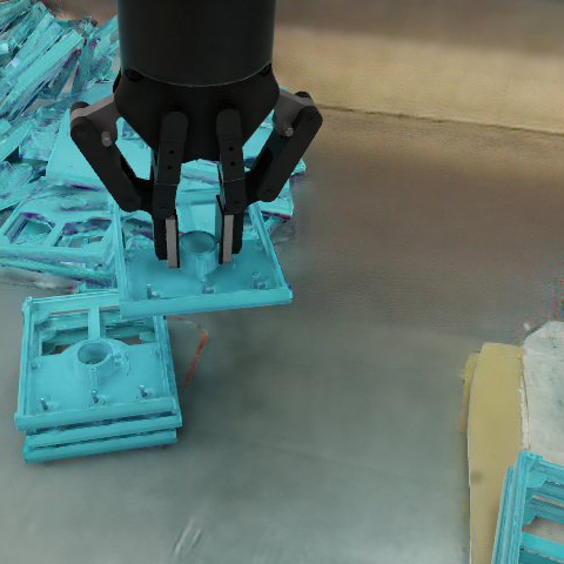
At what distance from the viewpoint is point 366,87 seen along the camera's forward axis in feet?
2.760

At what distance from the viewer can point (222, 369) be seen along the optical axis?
0.548 meters

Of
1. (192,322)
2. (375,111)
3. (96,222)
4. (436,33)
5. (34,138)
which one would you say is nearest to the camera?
(192,322)

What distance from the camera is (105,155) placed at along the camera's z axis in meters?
0.383

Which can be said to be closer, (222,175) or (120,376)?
(222,175)

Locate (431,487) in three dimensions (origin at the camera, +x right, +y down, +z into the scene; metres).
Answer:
(0.095, 0.130, 0.476)

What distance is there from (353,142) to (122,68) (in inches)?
18.85

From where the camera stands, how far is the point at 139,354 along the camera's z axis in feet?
1.656

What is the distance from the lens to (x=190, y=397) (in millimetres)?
526

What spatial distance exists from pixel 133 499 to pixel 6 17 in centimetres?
58.5

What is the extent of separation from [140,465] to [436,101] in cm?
54.0

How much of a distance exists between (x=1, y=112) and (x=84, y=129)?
383mm

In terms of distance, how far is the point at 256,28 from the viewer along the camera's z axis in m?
0.341

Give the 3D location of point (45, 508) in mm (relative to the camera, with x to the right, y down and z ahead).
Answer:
(-146, 139, 453)

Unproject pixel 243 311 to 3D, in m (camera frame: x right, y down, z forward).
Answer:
(-0.031, 0.024, 0.598)

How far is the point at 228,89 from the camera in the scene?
37.6 cm

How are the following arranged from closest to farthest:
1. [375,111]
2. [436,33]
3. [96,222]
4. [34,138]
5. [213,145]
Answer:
[213,145] → [96,222] → [34,138] → [436,33] → [375,111]

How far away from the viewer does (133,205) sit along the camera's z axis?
40.3 cm

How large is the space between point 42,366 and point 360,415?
0.218 m

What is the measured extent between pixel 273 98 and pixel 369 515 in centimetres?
25.4

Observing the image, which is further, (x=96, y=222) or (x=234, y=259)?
(x=96, y=222)

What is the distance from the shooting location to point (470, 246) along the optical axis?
675 millimetres

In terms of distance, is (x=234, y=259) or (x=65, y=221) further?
(x=65, y=221)
